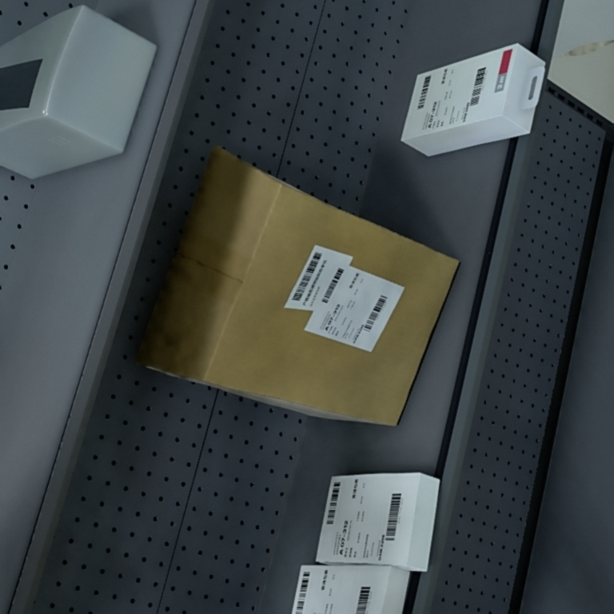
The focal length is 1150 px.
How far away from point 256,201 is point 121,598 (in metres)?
0.51

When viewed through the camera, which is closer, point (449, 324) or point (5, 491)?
point (5, 491)

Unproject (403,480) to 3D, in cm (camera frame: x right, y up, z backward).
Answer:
(10.8, -19.5, -128.8)

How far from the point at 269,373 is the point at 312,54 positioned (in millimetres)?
534

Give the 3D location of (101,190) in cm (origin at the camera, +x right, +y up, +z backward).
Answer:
(-20.9, 11.8, -116.0)

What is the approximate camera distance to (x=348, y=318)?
4.308 ft

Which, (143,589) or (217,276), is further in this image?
(143,589)

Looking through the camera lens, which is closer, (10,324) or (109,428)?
(10,324)

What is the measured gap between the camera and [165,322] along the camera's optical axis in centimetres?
134.1

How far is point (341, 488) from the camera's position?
1.37 metres

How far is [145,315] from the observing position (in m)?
1.42

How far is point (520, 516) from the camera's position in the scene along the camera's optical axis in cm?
179.0

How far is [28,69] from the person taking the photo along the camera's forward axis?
3.779ft

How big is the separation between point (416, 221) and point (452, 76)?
190mm

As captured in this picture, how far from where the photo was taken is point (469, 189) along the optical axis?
1.43 m

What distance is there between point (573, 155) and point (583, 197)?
7.1 centimetres

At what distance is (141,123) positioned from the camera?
113.9 cm
